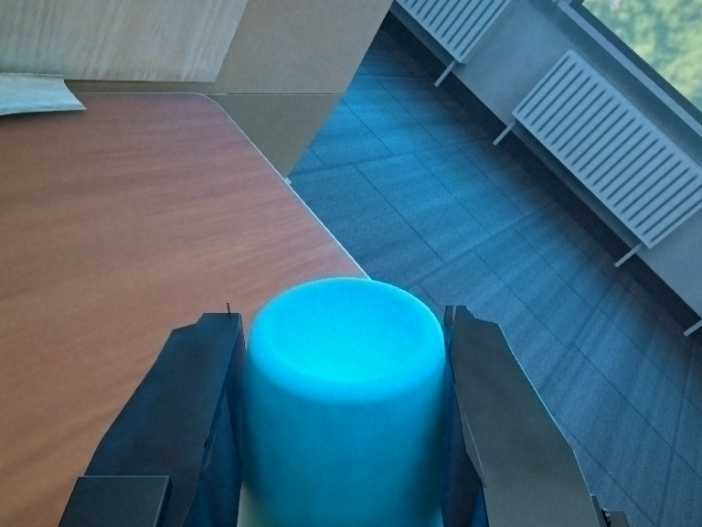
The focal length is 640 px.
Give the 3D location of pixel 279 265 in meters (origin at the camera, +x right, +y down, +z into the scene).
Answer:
(-0.035, 0.001, 0.311)

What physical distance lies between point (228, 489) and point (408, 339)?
3.6cm

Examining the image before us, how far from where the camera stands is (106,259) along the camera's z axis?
24.8 cm

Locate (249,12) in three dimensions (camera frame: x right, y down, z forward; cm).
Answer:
(-6.0, -14.7, 37.3)

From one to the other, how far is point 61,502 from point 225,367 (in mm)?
114

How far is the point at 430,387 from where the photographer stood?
94 mm

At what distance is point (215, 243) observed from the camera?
0.962 ft

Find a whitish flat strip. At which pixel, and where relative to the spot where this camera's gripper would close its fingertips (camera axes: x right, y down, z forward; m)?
(21, 89), offset (-0.142, -0.093, 0.161)

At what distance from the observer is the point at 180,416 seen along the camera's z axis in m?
0.089

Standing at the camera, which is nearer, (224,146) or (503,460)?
(503,460)

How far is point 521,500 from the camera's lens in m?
0.078

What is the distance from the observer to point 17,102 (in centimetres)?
27.0

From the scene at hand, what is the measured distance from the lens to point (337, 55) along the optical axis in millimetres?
482

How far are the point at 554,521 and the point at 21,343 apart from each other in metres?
0.182

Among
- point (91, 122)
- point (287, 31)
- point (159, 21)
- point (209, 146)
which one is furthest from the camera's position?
point (287, 31)

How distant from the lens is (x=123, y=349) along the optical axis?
22.5 cm

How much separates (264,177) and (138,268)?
0.394ft

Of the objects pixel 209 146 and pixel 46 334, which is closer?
pixel 46 334
